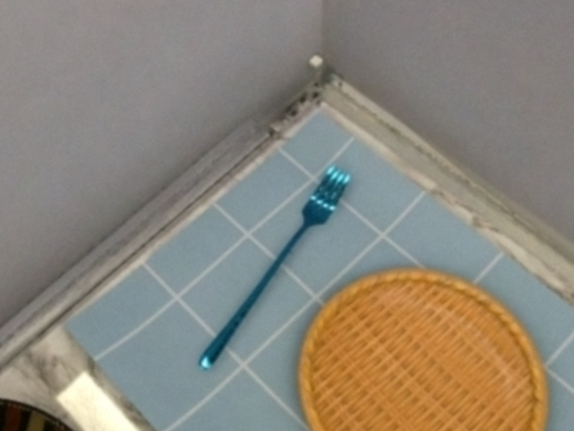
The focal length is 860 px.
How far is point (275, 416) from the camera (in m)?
0.66
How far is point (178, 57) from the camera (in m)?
0.71
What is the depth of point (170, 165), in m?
0.81
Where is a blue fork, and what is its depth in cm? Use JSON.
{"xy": [316, 217], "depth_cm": 75.2}
